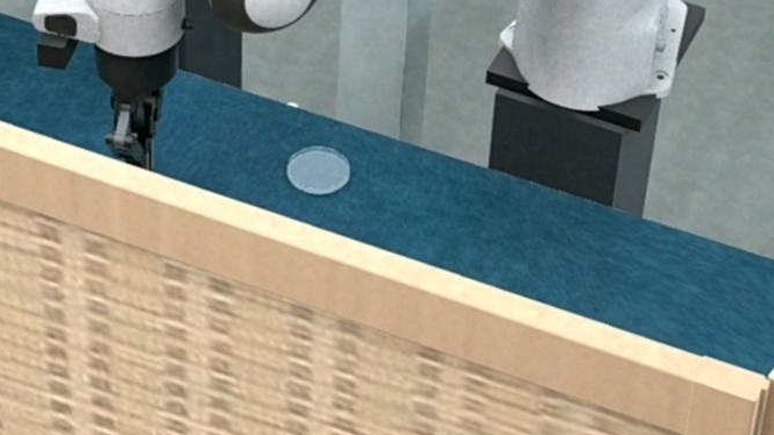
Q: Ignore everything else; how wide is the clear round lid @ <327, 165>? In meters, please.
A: 0.06 m.
